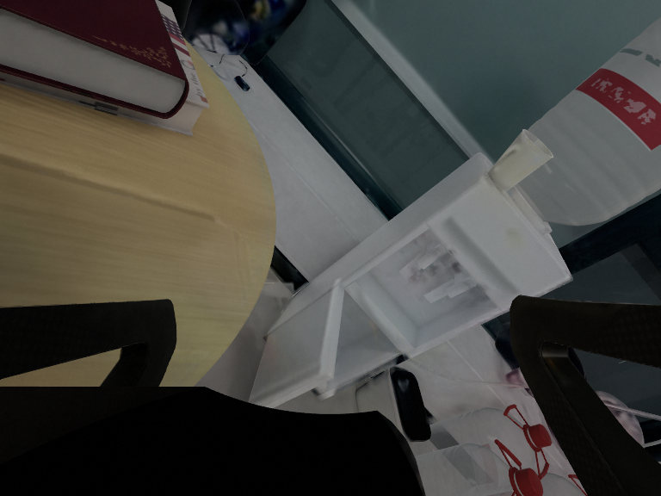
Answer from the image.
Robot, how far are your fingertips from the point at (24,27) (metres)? Close to 0.251 metres.
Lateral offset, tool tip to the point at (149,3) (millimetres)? From here, 153 millimetres left.
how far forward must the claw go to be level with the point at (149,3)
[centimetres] 24.1 centimetres more.
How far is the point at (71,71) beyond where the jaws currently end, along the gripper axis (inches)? 6.4 inches ahead.
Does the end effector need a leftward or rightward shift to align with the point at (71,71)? Left, as far as I can tell.
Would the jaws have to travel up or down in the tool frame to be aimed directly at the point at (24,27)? Go up.
